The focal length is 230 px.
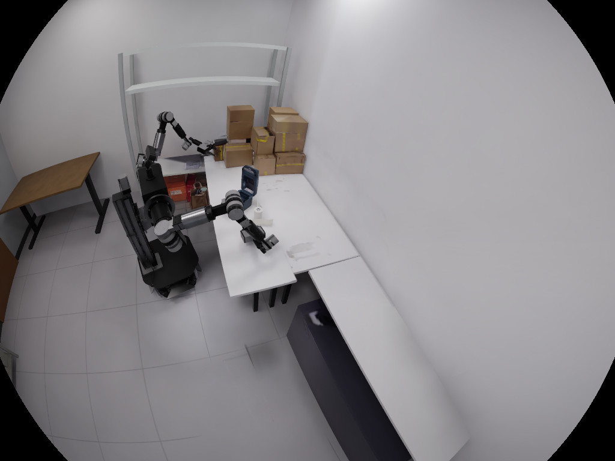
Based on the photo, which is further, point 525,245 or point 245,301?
point 245,301

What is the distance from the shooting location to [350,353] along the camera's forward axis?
1188 millimetres

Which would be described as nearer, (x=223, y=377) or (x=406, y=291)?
(x=406, y=291)

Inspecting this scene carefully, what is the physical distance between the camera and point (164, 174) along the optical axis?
2.162m

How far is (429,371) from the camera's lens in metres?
1.040

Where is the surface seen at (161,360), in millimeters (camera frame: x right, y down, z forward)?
(-1147, 1024, 1346)

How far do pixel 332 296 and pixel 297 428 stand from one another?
1.082 m

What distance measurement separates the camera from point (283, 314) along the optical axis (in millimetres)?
1907

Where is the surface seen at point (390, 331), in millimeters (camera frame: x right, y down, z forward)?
(489, 595, 1208)

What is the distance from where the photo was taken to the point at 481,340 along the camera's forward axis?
2.552 feet

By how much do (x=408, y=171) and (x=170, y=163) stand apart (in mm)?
2540

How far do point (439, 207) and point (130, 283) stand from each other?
2.517 m

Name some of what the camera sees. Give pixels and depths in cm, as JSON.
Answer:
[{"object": "large cardboard box", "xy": [244, 153], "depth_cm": 199.1}, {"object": "big cardboard box", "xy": [244, 127], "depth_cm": 194.1}]

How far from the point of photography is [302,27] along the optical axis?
1.640 metres

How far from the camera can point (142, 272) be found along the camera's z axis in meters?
1.505

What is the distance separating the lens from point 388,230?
51.15 inches

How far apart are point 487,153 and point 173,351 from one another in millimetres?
2315

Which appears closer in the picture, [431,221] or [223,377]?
[431,221]
